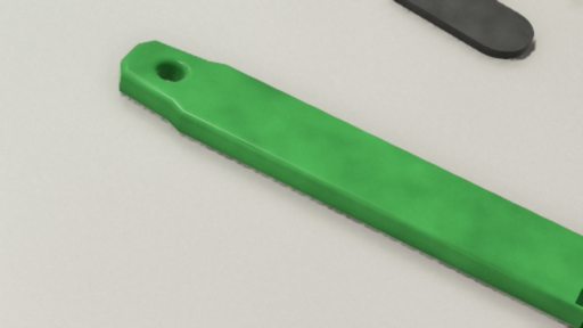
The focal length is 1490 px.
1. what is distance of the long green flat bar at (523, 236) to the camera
0.518 m
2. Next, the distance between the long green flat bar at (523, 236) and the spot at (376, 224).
0.051 m
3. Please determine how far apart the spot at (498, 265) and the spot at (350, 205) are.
0.055 m
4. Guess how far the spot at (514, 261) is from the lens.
0.508 m
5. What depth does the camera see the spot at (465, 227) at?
0.516 m
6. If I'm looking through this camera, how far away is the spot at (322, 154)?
0.529 m
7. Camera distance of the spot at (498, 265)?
0.506 m
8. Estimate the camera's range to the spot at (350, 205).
0.520 m
